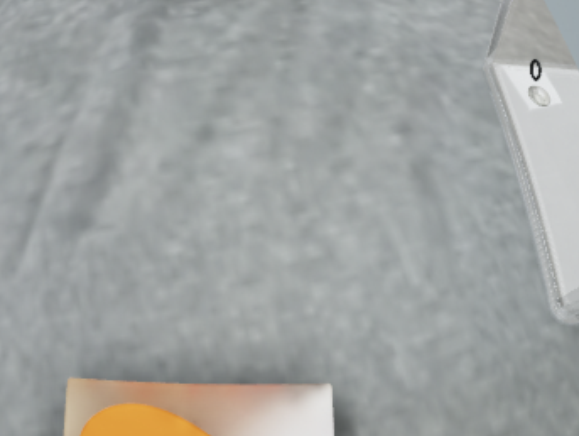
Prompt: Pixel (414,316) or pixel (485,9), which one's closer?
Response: Pixel (414,316).

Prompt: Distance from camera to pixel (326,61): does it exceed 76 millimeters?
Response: Yes.

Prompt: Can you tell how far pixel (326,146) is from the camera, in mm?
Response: 135 millimeters.

